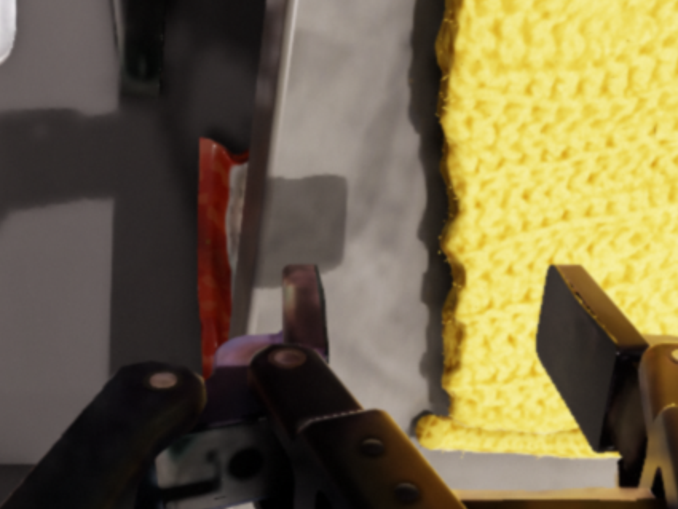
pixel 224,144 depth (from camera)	36.5 centimetres
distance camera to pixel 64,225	36.4 centimetres
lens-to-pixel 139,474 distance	10.1 centimetres
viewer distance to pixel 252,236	25.6 centimetres
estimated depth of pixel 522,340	25.7 centimetres
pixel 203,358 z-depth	39.3 centimetres
